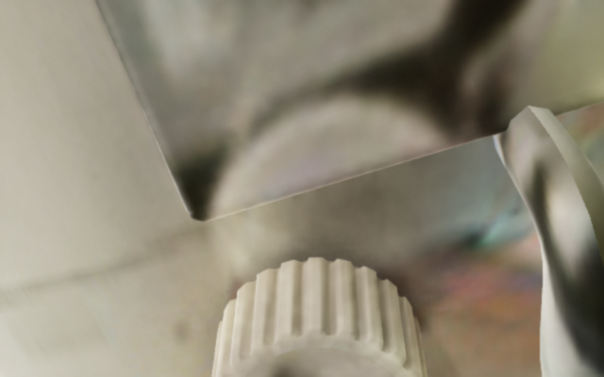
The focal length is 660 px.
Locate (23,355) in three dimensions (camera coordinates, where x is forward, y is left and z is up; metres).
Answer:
(0.149, 0.063, -0.038)

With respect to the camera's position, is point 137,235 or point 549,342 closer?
point 549,342

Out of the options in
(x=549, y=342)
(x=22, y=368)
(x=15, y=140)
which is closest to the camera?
(x=549, y=342)

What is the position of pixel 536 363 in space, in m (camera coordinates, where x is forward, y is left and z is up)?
(0.141, -0.050, -0.037)

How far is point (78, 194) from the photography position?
12.6 centimetres

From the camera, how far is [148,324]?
0.138 m

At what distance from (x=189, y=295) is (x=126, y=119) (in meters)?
0.039

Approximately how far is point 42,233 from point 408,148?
0.074 m

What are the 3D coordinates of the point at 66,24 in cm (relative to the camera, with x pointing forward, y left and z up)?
(11.4, 4.1, 2.8)

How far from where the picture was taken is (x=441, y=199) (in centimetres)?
12.7

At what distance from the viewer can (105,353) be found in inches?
5.61

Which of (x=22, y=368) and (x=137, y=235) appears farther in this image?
(x=22, y=368)

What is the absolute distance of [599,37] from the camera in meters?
0.102

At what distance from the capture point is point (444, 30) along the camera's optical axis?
0.102 metres

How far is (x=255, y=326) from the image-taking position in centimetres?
11.3

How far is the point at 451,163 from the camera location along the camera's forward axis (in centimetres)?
12.3

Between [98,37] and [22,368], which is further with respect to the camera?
[22,368]

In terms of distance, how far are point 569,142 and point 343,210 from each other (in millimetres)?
46

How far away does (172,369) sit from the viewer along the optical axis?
5.61 inches

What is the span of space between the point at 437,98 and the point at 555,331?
39mm

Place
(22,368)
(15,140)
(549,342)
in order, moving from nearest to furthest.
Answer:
(549,342) → (15,140) → (22,368)

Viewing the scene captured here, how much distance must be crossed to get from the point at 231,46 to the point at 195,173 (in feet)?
0.074

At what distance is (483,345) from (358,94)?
0.066 meters
